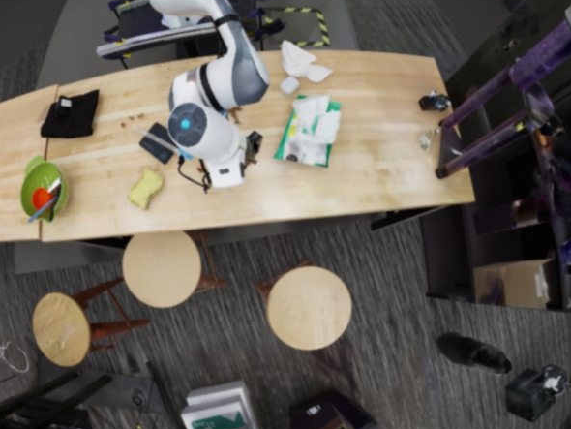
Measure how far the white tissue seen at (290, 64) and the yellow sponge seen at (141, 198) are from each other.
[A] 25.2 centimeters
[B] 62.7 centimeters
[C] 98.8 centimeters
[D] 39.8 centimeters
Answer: B
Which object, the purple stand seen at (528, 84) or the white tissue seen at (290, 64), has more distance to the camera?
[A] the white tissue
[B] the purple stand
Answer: A
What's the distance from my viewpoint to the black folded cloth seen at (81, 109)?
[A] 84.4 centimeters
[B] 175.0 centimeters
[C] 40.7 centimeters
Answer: A
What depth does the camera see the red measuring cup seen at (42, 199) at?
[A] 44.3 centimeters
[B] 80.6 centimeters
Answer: B
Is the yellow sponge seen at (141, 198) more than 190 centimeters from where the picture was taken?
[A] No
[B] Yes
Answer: A
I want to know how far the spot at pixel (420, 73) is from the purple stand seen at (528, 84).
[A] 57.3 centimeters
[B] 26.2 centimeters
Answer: A
